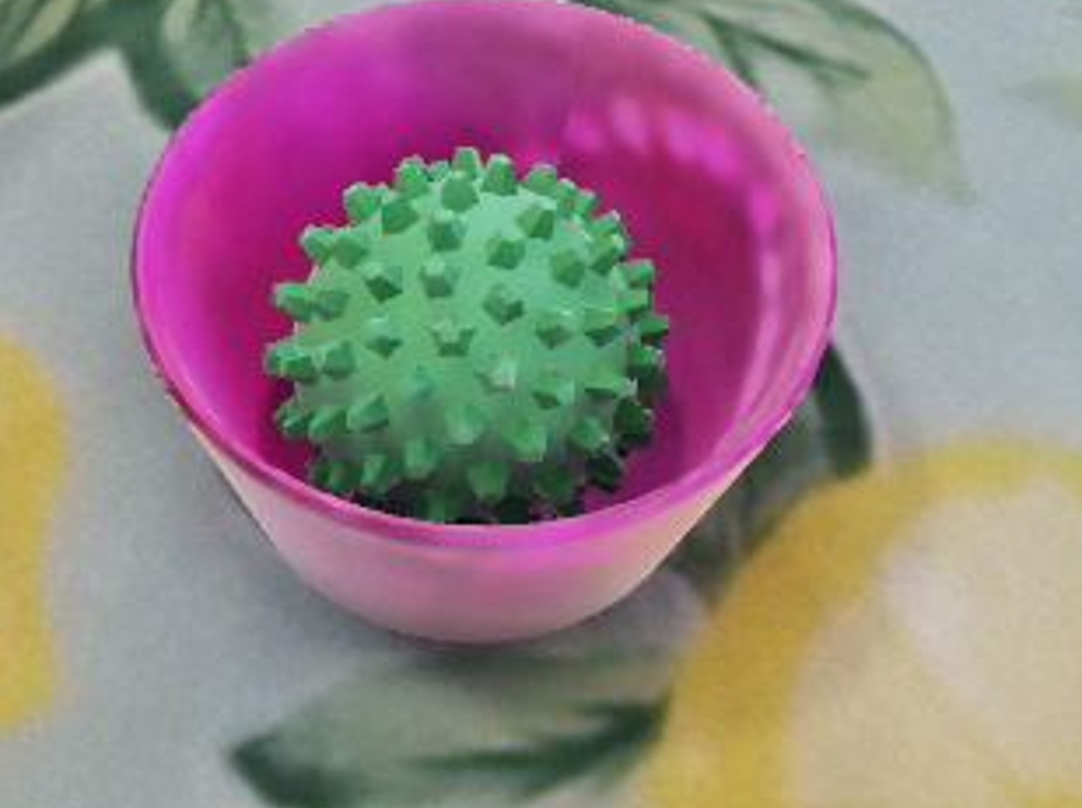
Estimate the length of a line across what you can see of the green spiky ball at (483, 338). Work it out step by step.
Physical size ≈ 3.2 cm
Edge pixels: (294, 326), (661, 351)
Size in pixels = sqrt((661 - 294)^2 + (351 - 326)^2) = 368 px
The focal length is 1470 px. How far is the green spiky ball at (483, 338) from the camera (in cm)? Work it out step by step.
Depth = focal length * physical size / size in pixels = 1470 * 3.2 / 368 = 12.8 cm
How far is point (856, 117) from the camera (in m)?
0.174
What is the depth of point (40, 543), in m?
0.149
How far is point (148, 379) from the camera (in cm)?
15.9
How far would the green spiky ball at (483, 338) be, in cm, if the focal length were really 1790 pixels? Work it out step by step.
Depth = focal length * physical size / size in pixels = 1790 * 3.2 / 368 = 15.6 cm
